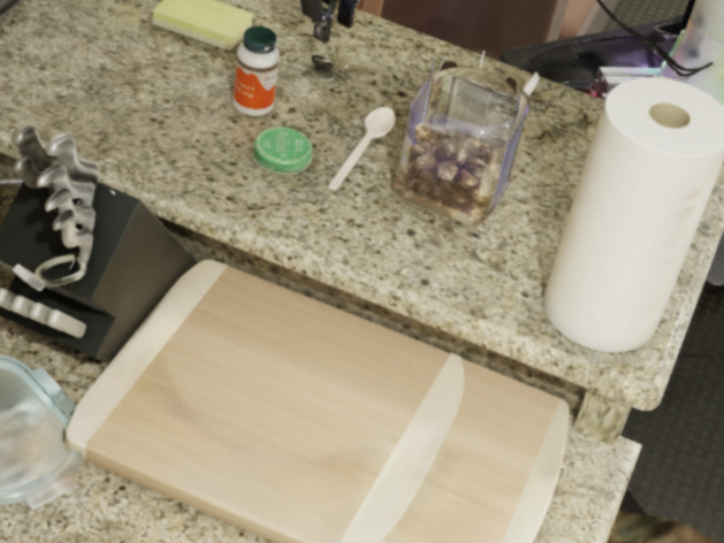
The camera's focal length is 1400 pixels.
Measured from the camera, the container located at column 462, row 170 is 5.3 feet away.
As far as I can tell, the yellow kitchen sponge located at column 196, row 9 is 6.1 feet from the camera.
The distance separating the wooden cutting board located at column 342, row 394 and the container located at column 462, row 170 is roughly 1.0 feet.
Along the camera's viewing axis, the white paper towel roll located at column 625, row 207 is 4.6 feet out.
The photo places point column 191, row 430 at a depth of 4.9 feet.
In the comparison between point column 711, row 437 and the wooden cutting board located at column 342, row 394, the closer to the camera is the wooden cutting board located at column 342, row 394.
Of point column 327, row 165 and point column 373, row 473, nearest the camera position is point column 373, row 473.
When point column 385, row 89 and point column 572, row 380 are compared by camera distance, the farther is point column 385, row 89.
